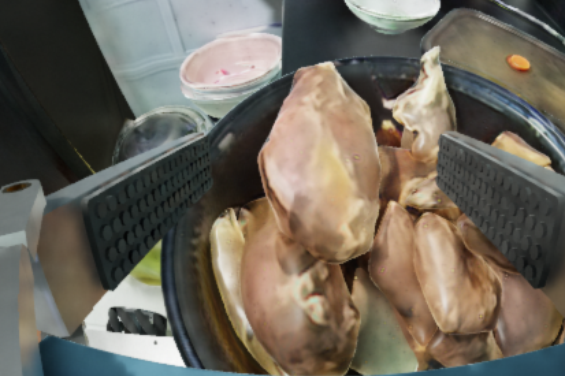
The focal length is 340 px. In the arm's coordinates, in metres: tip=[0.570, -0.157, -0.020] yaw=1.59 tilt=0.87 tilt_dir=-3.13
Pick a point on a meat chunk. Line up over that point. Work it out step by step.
Meat chunk: at (318, 208)
Going straight down, the gripper lands at: (324, 204)
Error right in the image ≈ -0.003 m
Error up in the image ≈ -0.003 m
Image right, in the arm's axes = (cos(yaw), sin(yaw)) = (cos(1.59), sin(1.59)) = (-0.019, 1.000)
Image up, in the arm's axes = (-sin(yaw), cos(yaw)) = (-1.000, -0.019)
Move = error right × image right + error up × image up = -0.003 × (-0.019, 1.000) + (-0.003) × (-1.000, -0.019) = (0.003, -0.003) m
Target = tip + move = (0.570, -0.157) + (0.003, -0.003) = (0.573, -0.160) m
Distance to move = √(0.003² + (-0.003)²) = 0.004 m
Lined up before moving (within 0.02 m)? 0.004 < 0.02, so yes
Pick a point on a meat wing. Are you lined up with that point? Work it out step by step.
Meat wing: at (434, 111)
Going straight down, the gripper lands at: (324, 204)
Error right in the image ≈ 0.079 m
Error up in the image ≈ 0.083 m
Image right, in the arm's axes = (cos(yaw), sin(yaw)) = (cos(1.59), sin(1.59)) = (-0.019, 1.000)
Image up, in the arm's axes = (-sin(yaw), cos(yaw)) = (-1.000, -0.019)
Move = error right × image right + error up × image up = 0.079 × (-0.019, 1.000) + 0.083 × (-1.000, -0.019) = (-0.085, 0.077) m
Target = tip + move = (0.570, -0.157) + (-0.085, 0.077) = (0.485, -0.080) m
Distance to move = √((-0.085)² + 0.077²) = 0.115 m
Lined up (within 0.02 m)? 0.115 ≥ 0.02, so no
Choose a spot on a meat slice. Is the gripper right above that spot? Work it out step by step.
Meat slice: at (405, 294)
Going straight down, the gripper lands at: (324, 204)
Error right in the image ≈ 0.046 m
Error up in the image ≈ -0.038 m
Image right, in the arm's axes = (cos(yaw), sin(yaw)) = (cos(1.59), sin(1.59)) = (-0.019, 1.000)
Image up, in the arm's axes = (-sin(yaw), cos(yaw)) = (-1.000, -0.019)
Move = error right × image right + error up × image up = 0.046 × (-0.019, 1.000) + (-0.038) × (-1.000, -0.019) = (0.037, 0.047) m
Target = tip + move = (0.570, -0.157) + (0.037, 0.047) = (0.607, -0.110) m
Distance to move = √(0.037² + 0.047²) = 0.060 m
Lined up (within 0.02 m)? 0.060 ≥ 0.02, so no
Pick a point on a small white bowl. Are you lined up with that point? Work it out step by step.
Small white bowl: at (412, 4)
Going straight down, the gripper lands at: (324, 204)
Error right in the image ≈ 0.114 m
Error up in the image ≈ 0.318 m
Image right, in the arm's axes = (cos(yaw), sin(yaw)) = (cos(1.59), sin(1.59)) = (-0.019, 1.000)
Image up, in the arm's axes = (-sin(yaw), cos(yaw)) = (-1.000, -0.019)
Move = error right × image right + error up × image up = 0.114 × (-0.019, 1.000) + 0.318 × (-1.000, -0.019) = (-0.320, 0.108) m
Target = tip + move = (0.570, -0.157) + (-0.320, 0.108) = (0.250, -0.049) m
Distance to move = √((-0.320)² + 0.108²) = 0.338 m
Lined up (within 0.02 m)? 0.338 ≥ 0.02, so no
